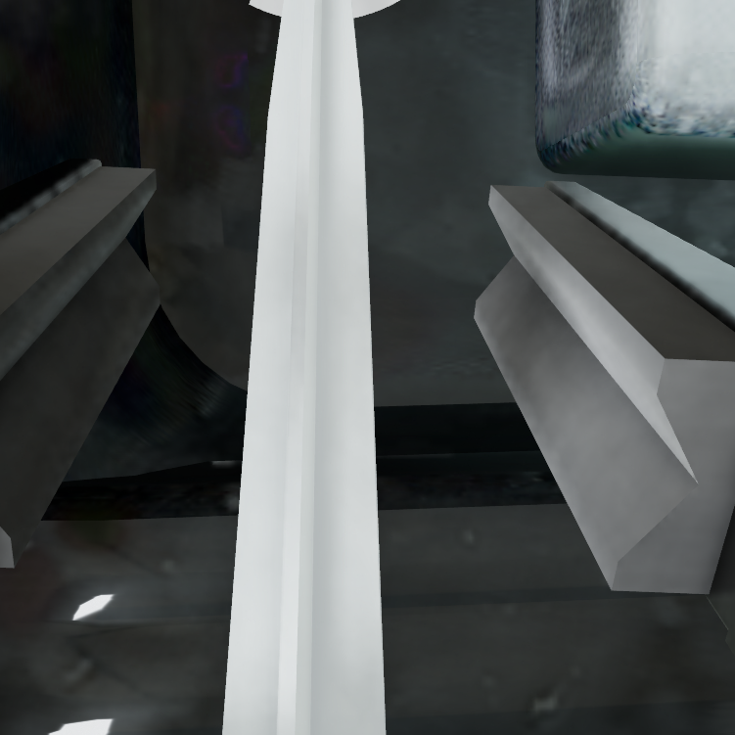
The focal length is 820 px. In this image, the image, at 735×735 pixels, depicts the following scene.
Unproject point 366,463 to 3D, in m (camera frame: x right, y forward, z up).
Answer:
(0.000, 0.146, -0.017)

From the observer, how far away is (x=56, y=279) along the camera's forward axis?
6.7cm

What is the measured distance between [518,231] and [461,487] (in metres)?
0.100

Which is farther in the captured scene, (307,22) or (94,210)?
(307,22)

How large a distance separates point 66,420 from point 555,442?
4.6 cm

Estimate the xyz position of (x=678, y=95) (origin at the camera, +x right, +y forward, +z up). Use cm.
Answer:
(7.2, 19.3, 6.3)

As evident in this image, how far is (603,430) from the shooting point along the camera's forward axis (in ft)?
0.242

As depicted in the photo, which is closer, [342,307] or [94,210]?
[94,210]

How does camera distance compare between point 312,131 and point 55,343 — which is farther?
point 312,131

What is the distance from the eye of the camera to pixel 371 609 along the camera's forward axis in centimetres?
13.5

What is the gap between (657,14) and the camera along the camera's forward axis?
0.190 meters

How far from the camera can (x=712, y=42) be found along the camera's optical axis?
18.9cm

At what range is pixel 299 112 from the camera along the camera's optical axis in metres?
0.170

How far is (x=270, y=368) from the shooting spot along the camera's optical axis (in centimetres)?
15.7

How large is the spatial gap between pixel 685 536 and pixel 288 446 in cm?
8.3

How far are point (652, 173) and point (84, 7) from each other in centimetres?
18.4

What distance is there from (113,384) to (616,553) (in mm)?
55

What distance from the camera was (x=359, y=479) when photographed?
14.5cm

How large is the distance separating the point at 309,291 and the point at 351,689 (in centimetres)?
7.0

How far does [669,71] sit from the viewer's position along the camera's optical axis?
19.1 centimetres

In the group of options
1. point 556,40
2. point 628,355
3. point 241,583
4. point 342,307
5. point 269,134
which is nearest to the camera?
point 628,355

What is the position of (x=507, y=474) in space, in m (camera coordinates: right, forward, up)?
(0.033, 0.194, -0.025)

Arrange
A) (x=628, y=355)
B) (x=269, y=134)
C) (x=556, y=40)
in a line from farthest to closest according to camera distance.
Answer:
1. (x=556, y=40)
2. (x=269, y=134)
3. (x=628, y=355)
